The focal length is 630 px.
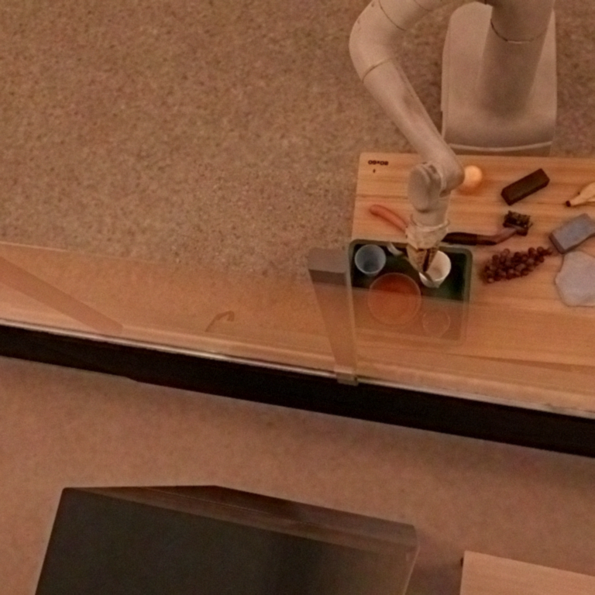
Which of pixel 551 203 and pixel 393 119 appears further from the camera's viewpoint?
pixel 551 203

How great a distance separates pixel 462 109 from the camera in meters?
2.108

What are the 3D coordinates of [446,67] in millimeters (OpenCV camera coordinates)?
(523, -808, 2224)

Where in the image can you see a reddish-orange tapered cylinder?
(386, 216)

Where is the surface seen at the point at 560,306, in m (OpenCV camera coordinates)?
(0.708, 0.024, 1.709)

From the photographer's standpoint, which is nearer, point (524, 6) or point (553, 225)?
point (524, 6)

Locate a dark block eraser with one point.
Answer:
[515, 192]

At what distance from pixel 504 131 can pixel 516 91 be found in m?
0.193

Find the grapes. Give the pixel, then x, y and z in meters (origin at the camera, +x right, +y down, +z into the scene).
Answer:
(503, 259), at (0.562, -0.103, 1.733)

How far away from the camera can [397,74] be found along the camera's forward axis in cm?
143.1

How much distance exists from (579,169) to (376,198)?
57.8cm

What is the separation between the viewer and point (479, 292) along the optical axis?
5.753 feet

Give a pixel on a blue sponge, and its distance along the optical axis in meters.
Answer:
(576, 234), 1.716 meters

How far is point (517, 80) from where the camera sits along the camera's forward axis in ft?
6.133

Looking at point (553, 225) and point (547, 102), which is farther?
point (547, 102)

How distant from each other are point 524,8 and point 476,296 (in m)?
0.744

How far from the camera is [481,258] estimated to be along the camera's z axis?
5.838ft

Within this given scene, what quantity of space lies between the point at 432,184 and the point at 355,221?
49.7cm

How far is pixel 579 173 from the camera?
1.803m

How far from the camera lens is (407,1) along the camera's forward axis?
4.410 feet

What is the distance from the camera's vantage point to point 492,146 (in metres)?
2.172
